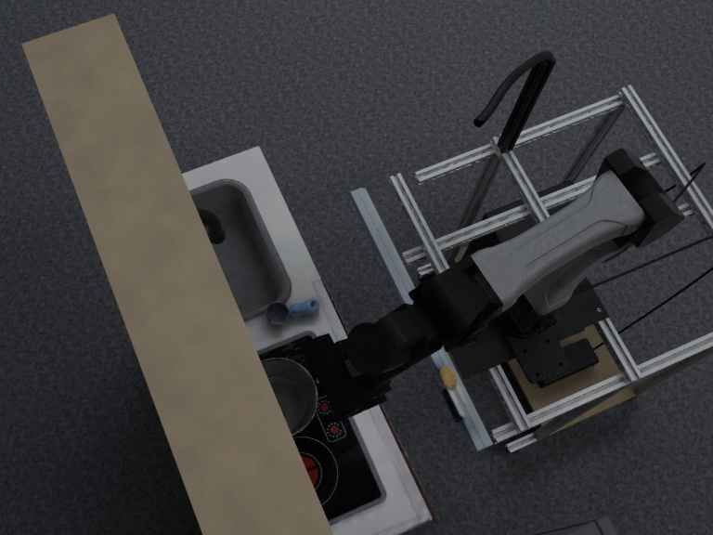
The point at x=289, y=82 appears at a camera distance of 7.3 ft.
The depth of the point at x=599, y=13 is 7.8 ft.
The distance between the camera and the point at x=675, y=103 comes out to 7.5 ft.
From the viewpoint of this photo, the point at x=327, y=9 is 7.6 ft away.
